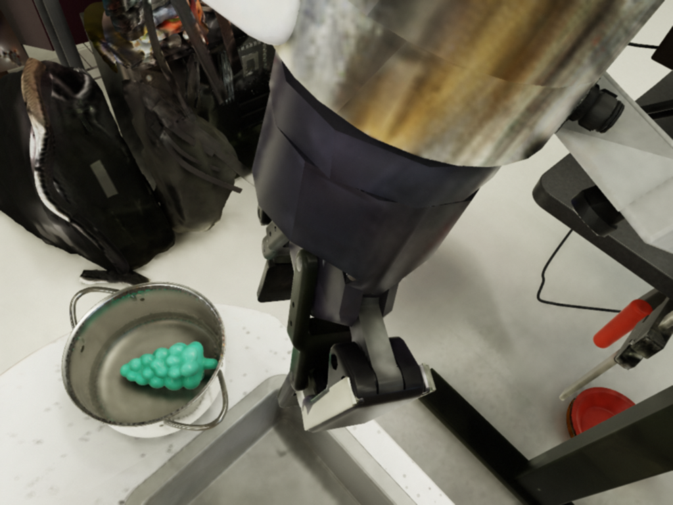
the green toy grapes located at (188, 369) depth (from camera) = 40.6 cm
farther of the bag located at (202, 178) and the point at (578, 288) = The point at (578, 288)
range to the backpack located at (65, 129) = 96.0 cm
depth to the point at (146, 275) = 114.9 cm
